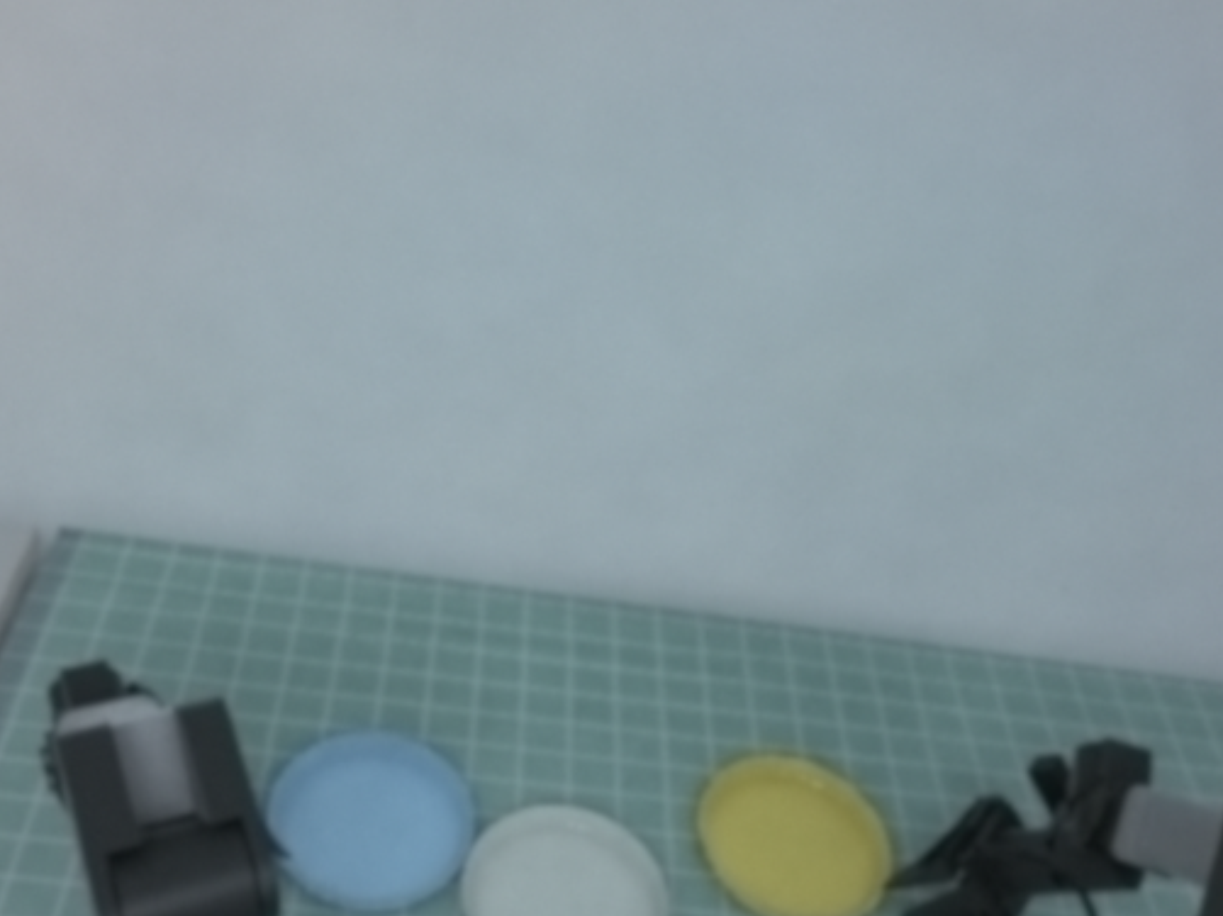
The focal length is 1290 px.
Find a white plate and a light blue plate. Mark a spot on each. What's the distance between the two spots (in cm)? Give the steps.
White plate: pixel (549, 868), depth ≈ 116.1 cm
Light blue plate: pixel (378, 841), depth ≈ 115.3 cm
Offset across the image ≈ 15.4 cm
Depth offset = 116.1 - 115.3 = 0.8 cm
Straight-line distance = √(offset across the image² + depth offset²) = √(15.4² + 0.8²) = 15.4 cm
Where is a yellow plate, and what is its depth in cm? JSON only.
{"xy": [785, 827], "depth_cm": 123.2}
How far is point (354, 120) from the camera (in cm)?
103.1
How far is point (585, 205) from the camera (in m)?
1.076
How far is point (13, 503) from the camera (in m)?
1.344
